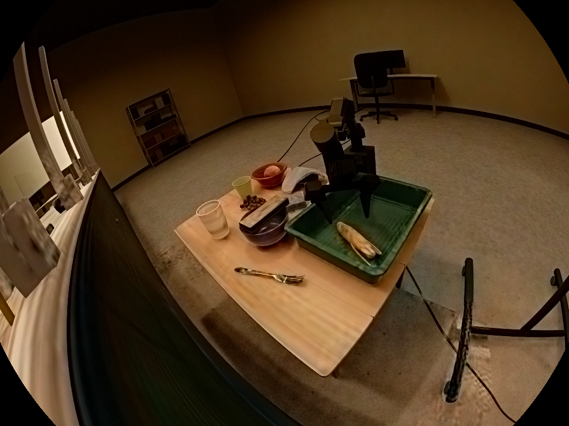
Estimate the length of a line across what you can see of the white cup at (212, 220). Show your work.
True size: about 7.4 cm
Edge pixels: (203, 225), (224, 215)
Size in the image = sqrt((224 - 203)^2 + (225 - 215)^2) = 23 px
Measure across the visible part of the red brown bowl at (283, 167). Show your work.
True size: about 13.0 cm
Edge pixels: (255, 179), (286, 169)
Size in the image = sqrt((286 - 255)^2 + (179 - 169)^2) = 33 px
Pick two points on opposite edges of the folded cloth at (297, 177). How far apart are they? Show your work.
True size: about 14.9 cm
Edge pixels: (281, 185), (316, 169)
Size in the image = sqrt((316 - 281)^2 + (185 - 169)^2) = 38 px
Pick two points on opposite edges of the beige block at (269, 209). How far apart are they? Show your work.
True size: about 15.2 cm
Edge pixels: (244, 229), (286, 197)
Size in the image = sqrt((286 - 244)^2 + (229 - 197)^2) = 53 px
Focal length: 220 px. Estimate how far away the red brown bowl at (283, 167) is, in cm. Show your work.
Distance = focal length * true size / size in the image = 220 * 13.0 / 33 = 86.7 cm
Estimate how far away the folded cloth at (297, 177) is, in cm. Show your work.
Distance = focal length * true size / size in the image = 220 * 14.9 / 38 = 86.3 cm
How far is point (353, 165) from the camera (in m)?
0.43
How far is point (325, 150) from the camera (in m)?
0.47
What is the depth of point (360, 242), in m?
0.48
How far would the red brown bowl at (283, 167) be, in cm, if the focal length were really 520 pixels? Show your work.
Distance = focal length * true size / size in the image = 520 * 13.0 / 33 = 204.8 cm
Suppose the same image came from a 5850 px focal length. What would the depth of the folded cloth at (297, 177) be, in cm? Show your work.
Distance = focal length * true size / size in the image = 5850 * 14.9 / 38 = 2293.8 cm
